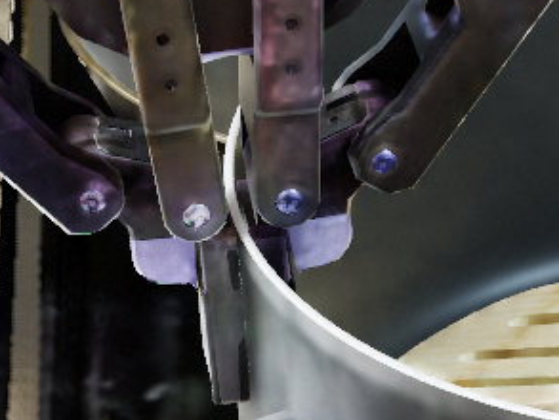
> How far away does the spot at [382, 60] sit from the point where this was shot? (in centimeters) Reply in plain English.
I'd say 73.5 cm.
> How far away does the spot at [369, 209] sit from the point where this was shot? (in centimeters) Reply in plain English.
I'd say 83.4 cm.
> How far away does the spot at [153, 308] sit from the point where this was shot? (in centimeters) Reply in plain English.
I'd say 95.2 cm.
> How far away does the spot at [254, 109] sit from the point where this was shot? (in centimeters) Reply in plain English.
I'd say 71.1 cm.
